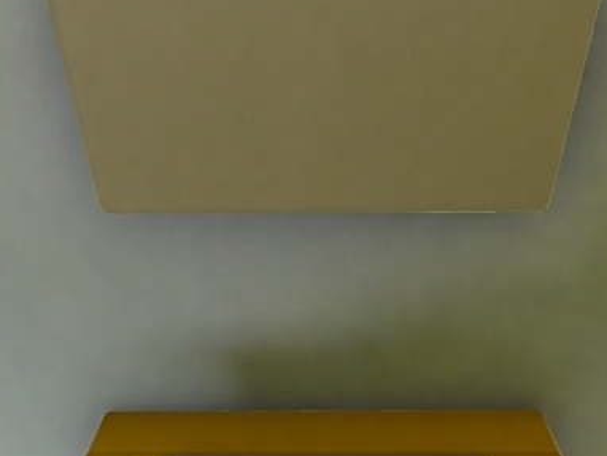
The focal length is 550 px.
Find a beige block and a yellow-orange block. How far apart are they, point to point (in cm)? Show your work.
Beige block: at (479, 40), depth ≈ 6.1 cm
Yellow-orange block: at (510, 436), depth ≈ 10.5 cm
Offset in the image plane ≈ 5.9 cm
Depth offset = 10.5 − 6.1 = 4.4 cm
Straight-line distance = √(offset in the image plane² + depth offset²) = √(5.9² + 4.4²) = 7.4 cm
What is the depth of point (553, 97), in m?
0.064
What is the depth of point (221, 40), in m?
0.061
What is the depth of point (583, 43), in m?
0.061
